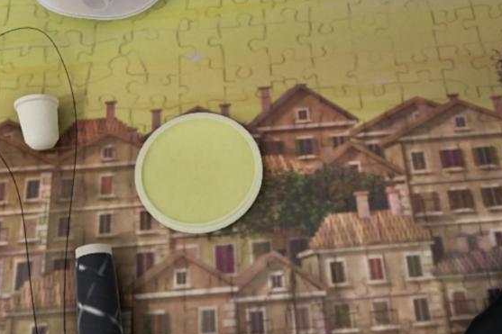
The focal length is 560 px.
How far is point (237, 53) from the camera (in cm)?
22.9
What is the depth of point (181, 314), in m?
0.19
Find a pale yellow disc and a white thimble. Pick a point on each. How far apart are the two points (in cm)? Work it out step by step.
Pale yellow disc: pixel (183, 177), depth ≈ 20.5 cm
White thimble: pixel (39, 109), depth ≈ 20.6 cm
Difference in the image plane ≈ 5.9 cm
Depth difference = 20.6 - 20.5 = 0.1 cm
Distance = √(difference in the image plane² + depth difference²) = √(5.9² + 0.1²) = 5.9 cm
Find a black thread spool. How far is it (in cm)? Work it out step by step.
Position in the image: (96, 283)
Opposite edges: (78, 330), (121, 326)
Apparent size = √((121 - 78)² + (330 - 326)²) = 43 px
True size ≈ 1.3 cm
Depth = focal length · true size / apparent size = 560 · 1.3 / 43 = 16.9 cm
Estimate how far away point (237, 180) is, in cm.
20.4
